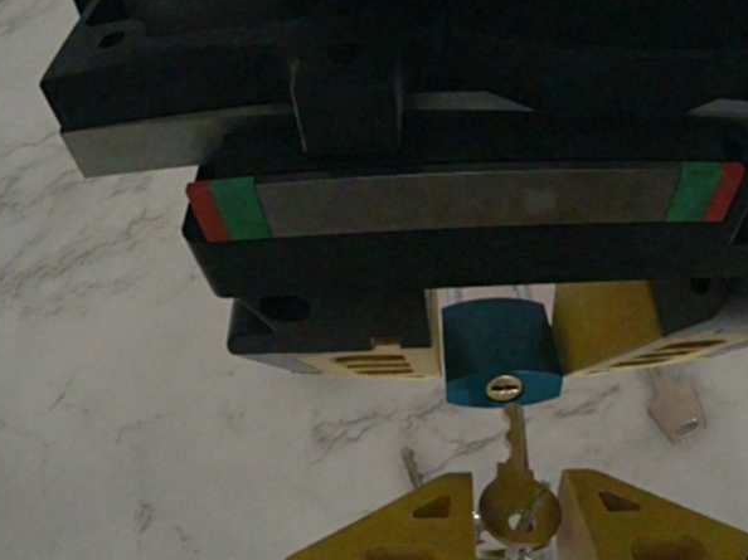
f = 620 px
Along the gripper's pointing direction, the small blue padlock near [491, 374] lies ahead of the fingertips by 23 millimeters.
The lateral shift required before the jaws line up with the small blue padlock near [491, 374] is 3 millimeters to the left.
